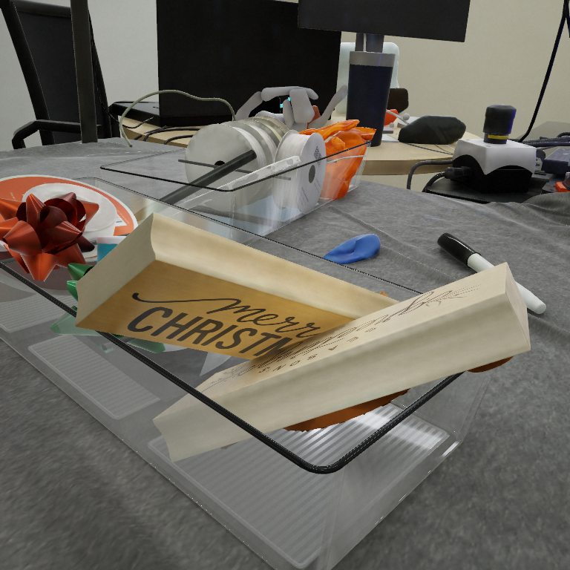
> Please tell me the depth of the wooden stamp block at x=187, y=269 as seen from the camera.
Approx. 175 millimeters
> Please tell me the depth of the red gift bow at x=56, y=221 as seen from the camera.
Approx. 271 millimeters
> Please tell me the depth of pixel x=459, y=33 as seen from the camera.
Approx. 1492 millimeters
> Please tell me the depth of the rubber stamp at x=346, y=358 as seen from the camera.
Approx. 180 millimeters
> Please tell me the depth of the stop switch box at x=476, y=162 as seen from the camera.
Approx. 728 millimeters
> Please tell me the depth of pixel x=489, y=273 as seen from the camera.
Approx. 195 millimeters
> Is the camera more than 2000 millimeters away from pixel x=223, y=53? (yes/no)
No
